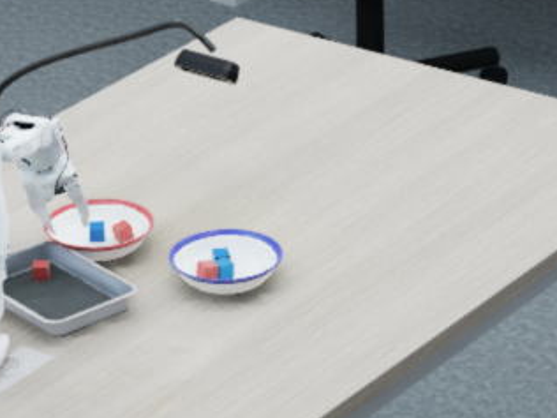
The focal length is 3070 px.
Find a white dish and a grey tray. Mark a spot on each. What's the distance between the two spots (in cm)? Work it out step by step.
White dish: pixel (254, 263), depth ≈ 383.4 cm
Grey tray: pixel (96, 291), depth ≈ 380.4 cm
Offset across the image ≈ 20.1 cm
Depth offset = 383.4 - 380.4 = 3.0 cm
Distance = √(offset across the image² + depth offset²) = √(20.1² + 3.0²) = 20.3 cm
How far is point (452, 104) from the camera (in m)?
4.263
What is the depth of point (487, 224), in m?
3.919
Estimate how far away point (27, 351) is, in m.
3.681
